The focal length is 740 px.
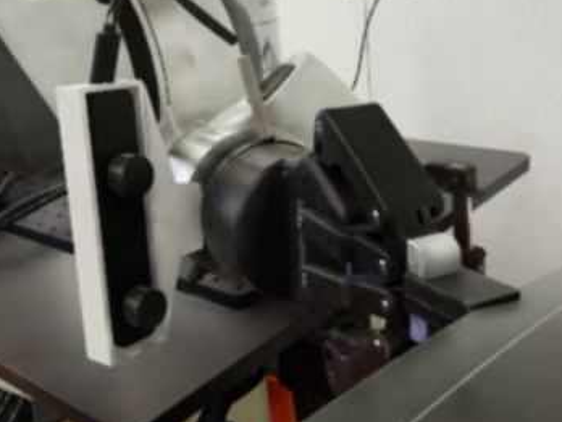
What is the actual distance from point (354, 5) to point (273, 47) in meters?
0.99

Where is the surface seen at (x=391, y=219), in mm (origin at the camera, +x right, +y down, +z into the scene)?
(40, 3, 266)

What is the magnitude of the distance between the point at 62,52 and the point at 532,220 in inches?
40.73

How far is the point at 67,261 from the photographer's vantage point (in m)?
0.69

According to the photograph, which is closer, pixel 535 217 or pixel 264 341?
pixel 264 341

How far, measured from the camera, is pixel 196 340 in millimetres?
538

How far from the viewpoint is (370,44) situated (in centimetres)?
160.1

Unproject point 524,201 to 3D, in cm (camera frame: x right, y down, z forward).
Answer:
(41.8, -1.7, 126.8)

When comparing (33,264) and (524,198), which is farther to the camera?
(524,198)

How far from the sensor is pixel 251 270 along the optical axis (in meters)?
0.34

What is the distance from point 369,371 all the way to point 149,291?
11.3 cm

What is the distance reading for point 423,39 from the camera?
1418mm

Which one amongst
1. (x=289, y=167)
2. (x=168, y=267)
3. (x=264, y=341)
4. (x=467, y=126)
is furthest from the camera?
(x=467, y=126)

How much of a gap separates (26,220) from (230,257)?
0.48 meters

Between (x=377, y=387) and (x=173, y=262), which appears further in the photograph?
(x=173, y=262)

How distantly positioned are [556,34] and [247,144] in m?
0.88

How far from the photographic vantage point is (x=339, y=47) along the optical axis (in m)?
1.75

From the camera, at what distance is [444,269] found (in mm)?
262

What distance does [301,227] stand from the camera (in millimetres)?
317

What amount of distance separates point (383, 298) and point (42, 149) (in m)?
0.22

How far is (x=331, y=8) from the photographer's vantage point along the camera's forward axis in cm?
174.1

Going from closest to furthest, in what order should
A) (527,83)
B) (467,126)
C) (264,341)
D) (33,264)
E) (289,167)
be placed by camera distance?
(289,167), (264,341), (33,264), (527,83), (467,126)

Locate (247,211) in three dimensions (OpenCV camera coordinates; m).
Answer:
(-0.015, 0.000, 0.334)
